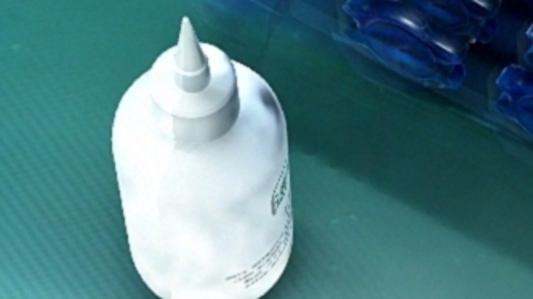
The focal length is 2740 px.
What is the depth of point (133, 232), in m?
0.869
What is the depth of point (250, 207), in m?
0.841
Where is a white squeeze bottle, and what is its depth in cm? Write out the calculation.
Position in the image: (210, 248)
Endpoints: (121, 198), (289, 179)
Size in the image = sqrt((289 - 121)**2 + (198 - 179)**2) = 169 px
True size ~ 5.2 cm
Distance from the camera = focal length * true size / size in the image = 2740 * 5.2 / 169 = 84.3 cm
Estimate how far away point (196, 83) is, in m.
0.807
